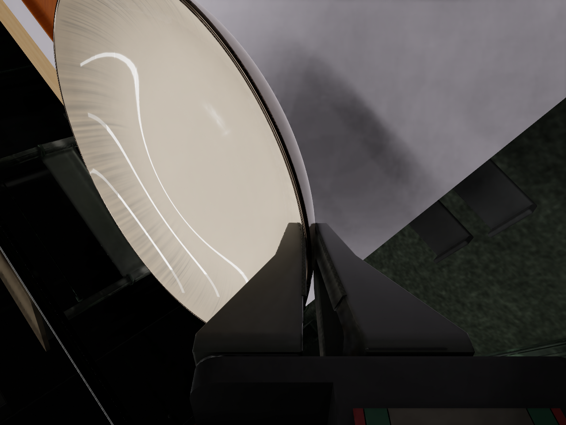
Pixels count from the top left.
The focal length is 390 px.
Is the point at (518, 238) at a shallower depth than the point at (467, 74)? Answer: no
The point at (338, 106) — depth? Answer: 22.6 cm
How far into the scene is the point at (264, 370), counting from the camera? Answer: 6.8 cm
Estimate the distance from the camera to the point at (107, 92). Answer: 21.8 cm
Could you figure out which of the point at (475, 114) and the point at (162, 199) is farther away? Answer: the point at (162, 199)
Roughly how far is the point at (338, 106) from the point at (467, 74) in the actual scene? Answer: 7.3 cm
